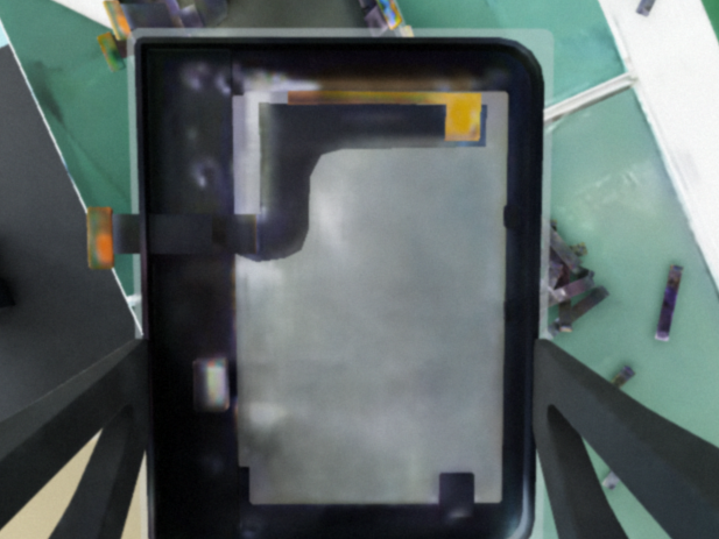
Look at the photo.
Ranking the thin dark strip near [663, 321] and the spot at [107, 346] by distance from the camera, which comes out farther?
spot at [107, 346]

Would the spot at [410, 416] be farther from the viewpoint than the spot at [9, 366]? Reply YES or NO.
NO

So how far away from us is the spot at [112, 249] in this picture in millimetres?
116

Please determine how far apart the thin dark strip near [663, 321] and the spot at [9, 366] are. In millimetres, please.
916

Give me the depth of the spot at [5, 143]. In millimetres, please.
809

